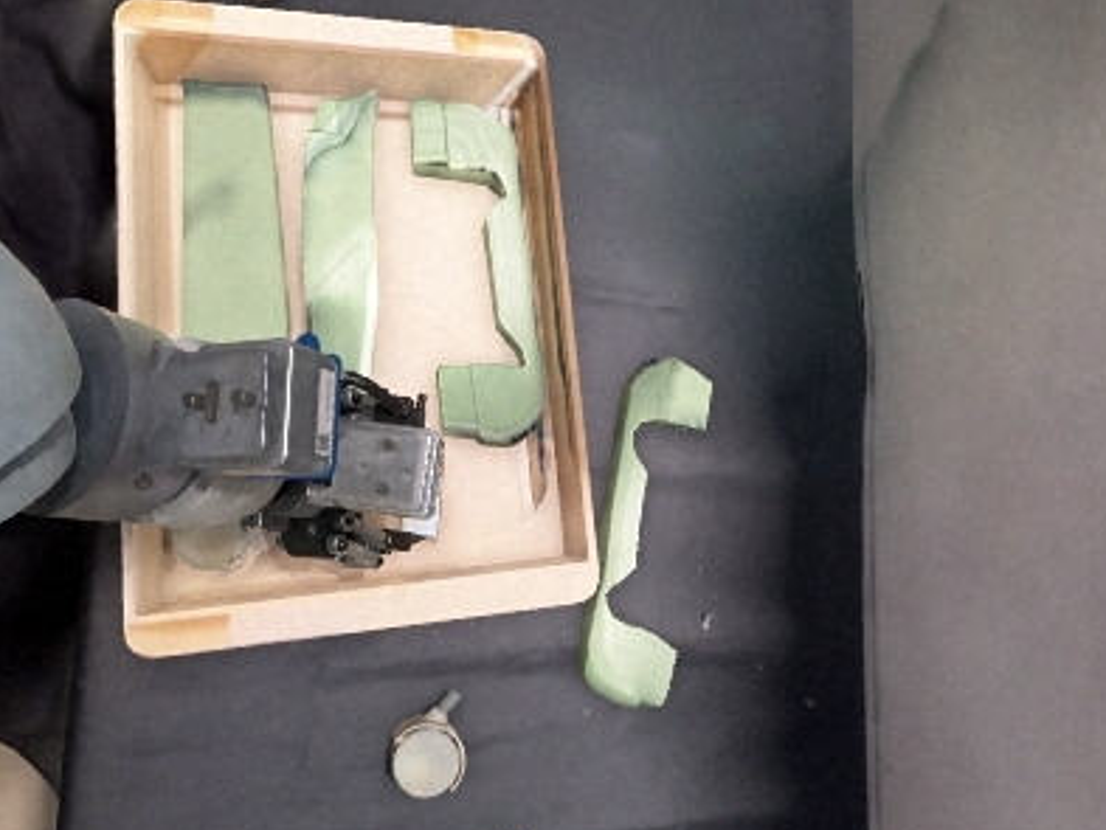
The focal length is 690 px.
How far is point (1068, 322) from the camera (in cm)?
41.4
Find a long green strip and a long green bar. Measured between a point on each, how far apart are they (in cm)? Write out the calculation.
Long green strip: at (339, 125), depth ≈ 48.7 cm
Long green bar: at (254, 271), depth ≈ 46.4 cm
Gap in the image plane ≈ 12.1 cm
Depth gap = 48.7 − 46.4 = 2.3 cm
Straight-line distance = √(gap in the image plane² + depth gap²) = √(12.1² + 2.3²) = 12.3 cm
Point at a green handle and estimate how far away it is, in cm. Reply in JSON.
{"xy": [637, 656], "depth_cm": 49.9}
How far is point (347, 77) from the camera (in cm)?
49.0
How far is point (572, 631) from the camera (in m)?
0.51
